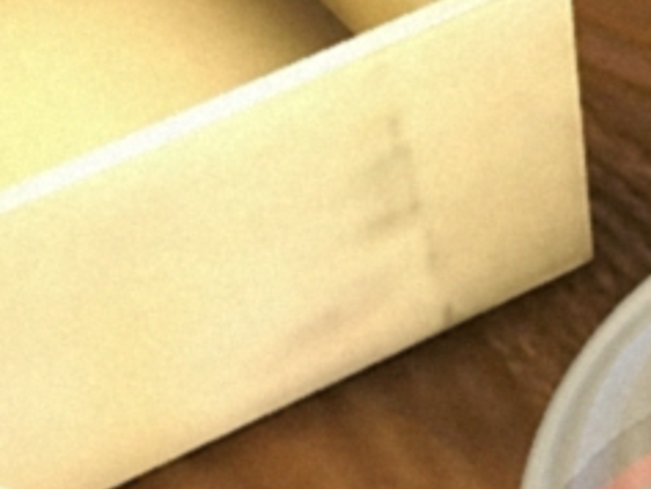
Depth of the spot at [210, 380] from the viewer, in millimetres?
=> 541 mm
At what distance from the camera does the spot at [23, 317] appear, in millimetres?
=> 514 mm
Please tell me the depth of the spot at [394, 473] as seen from the camera. (Unit: millimetres)
=> 540 mm
From the spot at [210, 380], how far is the spot at [284, 328], in millimetres?
=> 14 mm
